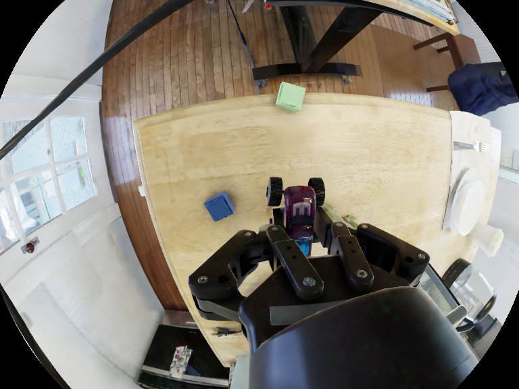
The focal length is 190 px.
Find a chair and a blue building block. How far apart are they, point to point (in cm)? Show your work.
Chair: pixel (416, 48), depth: about 82.5 cm
Blue building block: pixel (215, 206), depth: about 25.6 cm
Gap in the image plane: about 179.0 cm
Depth gap = 82.5 - 25.6 = 56.9 cm
Distance = sqrt(gap in the image plane^2 + depth gap^2) = sqrt(179.0^2 + 56.9^2) = 187.8 cm
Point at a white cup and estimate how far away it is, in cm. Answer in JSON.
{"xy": [472, 233], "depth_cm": 30.9}
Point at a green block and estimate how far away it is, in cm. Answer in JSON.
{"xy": [289, 94], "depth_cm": 21.2}
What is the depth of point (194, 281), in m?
0.078
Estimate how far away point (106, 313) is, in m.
0.849
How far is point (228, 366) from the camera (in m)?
0.474
